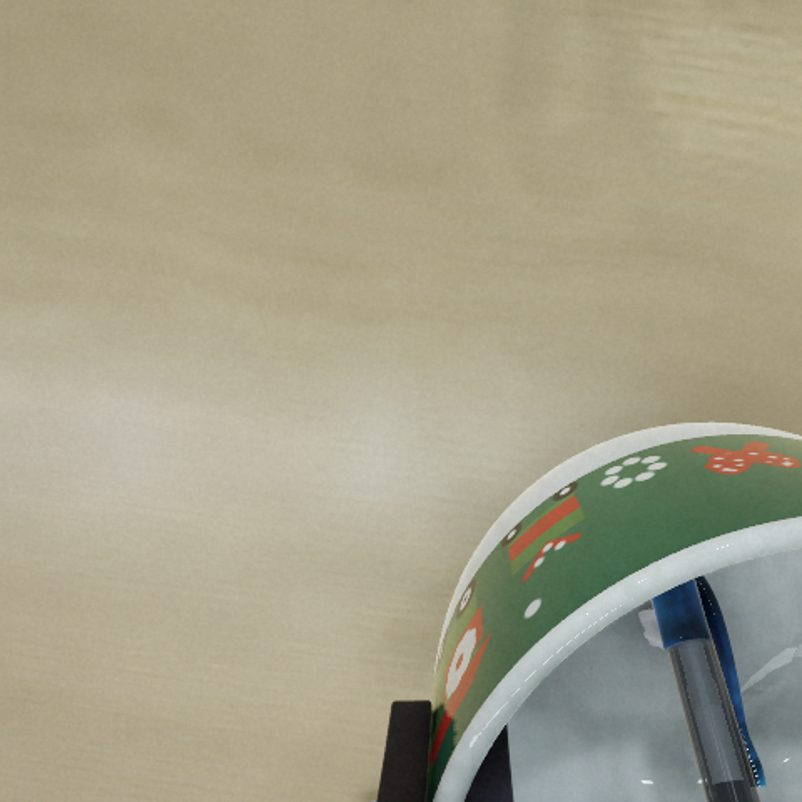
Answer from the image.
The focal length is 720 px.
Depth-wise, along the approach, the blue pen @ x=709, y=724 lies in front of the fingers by 1.4 cm.
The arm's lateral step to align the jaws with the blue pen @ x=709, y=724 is 5.2 cm right.
